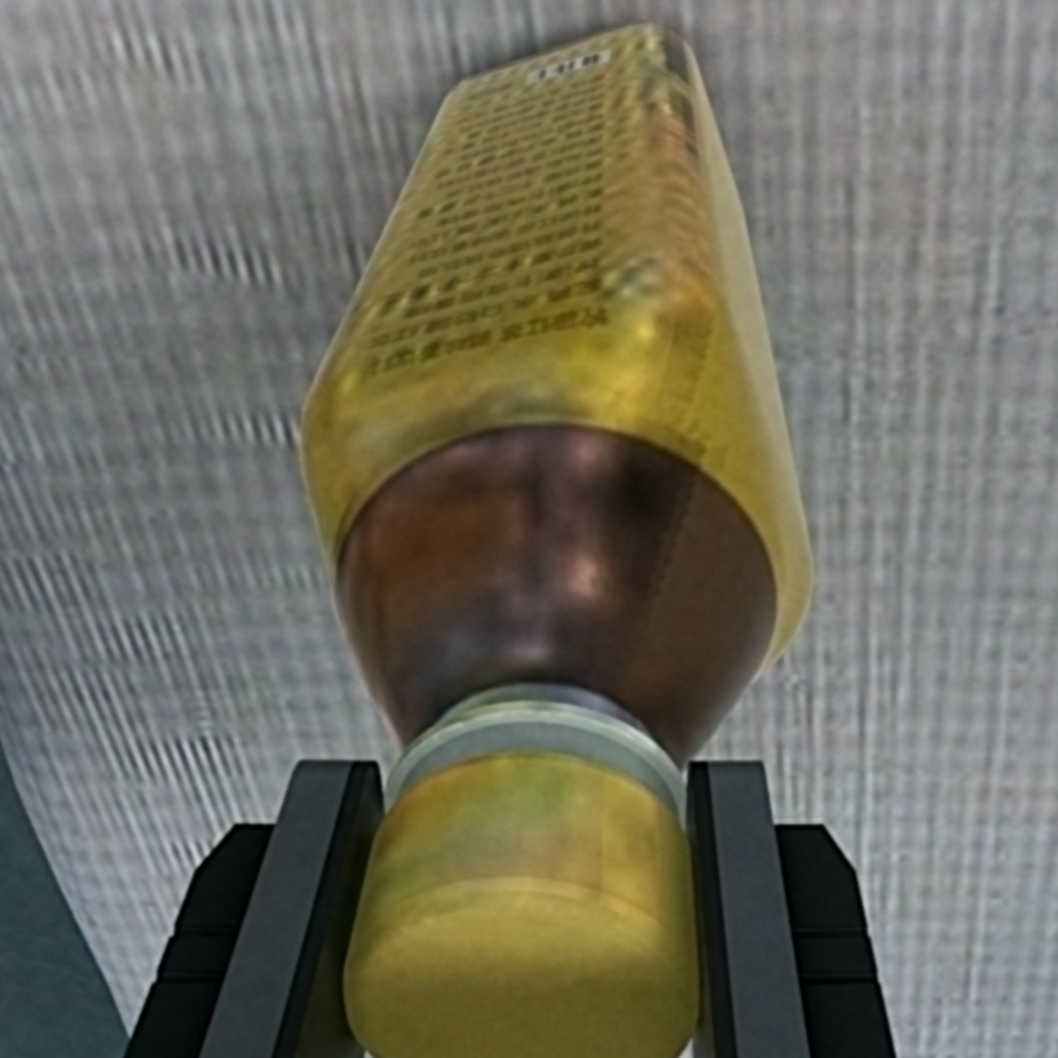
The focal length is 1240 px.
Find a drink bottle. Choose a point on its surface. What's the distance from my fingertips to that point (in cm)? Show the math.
Where the fingertips would meet: at (530, 884), depth ~ 11.2 cm
Drink bottle: at (583, 594), depth ~ 12.2 cm
Forward = object depth - fingertip depth = 12.2 - 11.2 = 1.0 cm
Right of the fingertips ~ 0.5 cm
Down from the fingertips ~ -2.4 cm
Total distance = sqrt(forward**2 + right**2 + down**2) = sqrt(1.0**2 + 0.5**2 + (-2.4)**2) = 2.6 cm
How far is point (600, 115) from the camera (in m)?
0.207
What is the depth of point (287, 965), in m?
0.092
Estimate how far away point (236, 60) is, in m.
0.285
